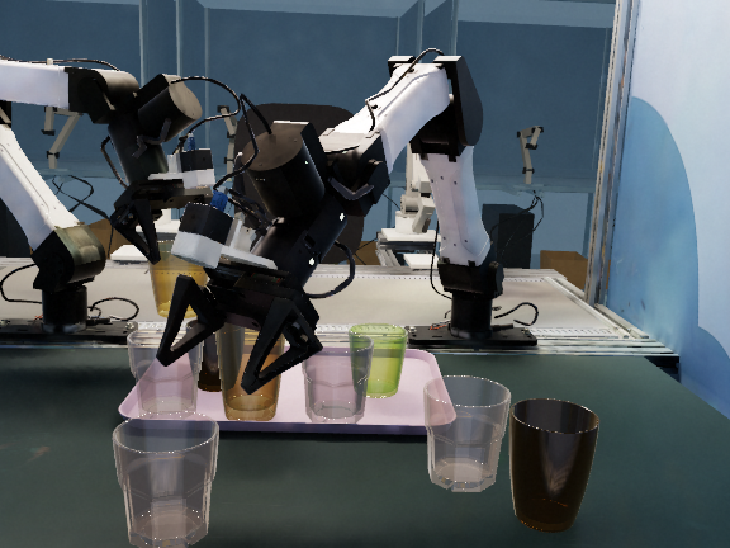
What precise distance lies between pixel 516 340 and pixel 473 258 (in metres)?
0.16

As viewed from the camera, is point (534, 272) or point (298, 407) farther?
point (534, 272)

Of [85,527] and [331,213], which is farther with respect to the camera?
[331,213]

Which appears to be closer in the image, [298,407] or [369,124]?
[369,124]

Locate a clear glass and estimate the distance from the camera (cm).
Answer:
(152, 445), 64.6 cm

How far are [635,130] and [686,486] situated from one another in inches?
30.21

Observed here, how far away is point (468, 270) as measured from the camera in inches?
42.95

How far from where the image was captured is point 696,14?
1130mm

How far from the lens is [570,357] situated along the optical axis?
1.12 m

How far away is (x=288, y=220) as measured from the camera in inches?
27.57

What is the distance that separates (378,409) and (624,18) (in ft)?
2.83

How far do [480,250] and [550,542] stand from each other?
0.51 meters

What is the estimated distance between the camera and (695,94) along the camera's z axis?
1.13 metres

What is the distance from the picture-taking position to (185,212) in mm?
612

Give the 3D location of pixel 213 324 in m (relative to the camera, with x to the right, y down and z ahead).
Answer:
(-0.144, 0.047, 0.713)

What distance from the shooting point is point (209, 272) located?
694 mm

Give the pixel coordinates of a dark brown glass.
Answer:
(550,502)

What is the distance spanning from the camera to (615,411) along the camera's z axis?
923 millimetres

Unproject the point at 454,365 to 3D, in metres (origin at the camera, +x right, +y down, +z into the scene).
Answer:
(0.127, 0.130, 1.066)
